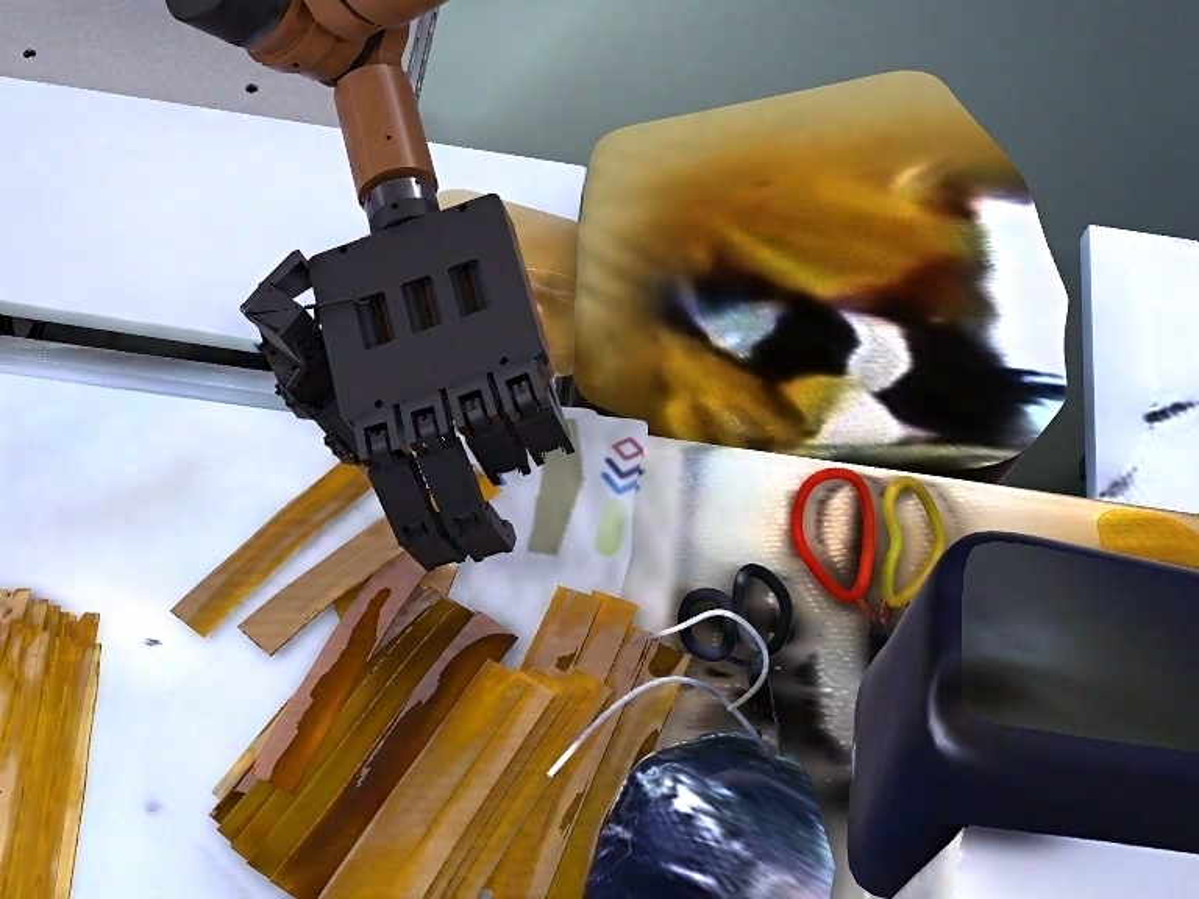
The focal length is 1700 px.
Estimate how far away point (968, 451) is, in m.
1.500
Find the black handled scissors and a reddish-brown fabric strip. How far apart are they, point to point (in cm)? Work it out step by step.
Black handled scissors: pixel (767, 578), depth ~ 115.5 cm
Reddish-brown fabric strip: pixel (345, 648), depth ~ 109.9 cm
Difference in the image plane ~ 28.0 cm
Depth difference = 115.5 - 109.9 = 5.6 cm
Distance = sqrt(difference in the image plane**2 + depth difference**2) = sqrt(28.0**2 + 5.6**2) = 28.6 cm
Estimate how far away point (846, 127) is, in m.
1.639
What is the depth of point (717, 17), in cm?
240.8
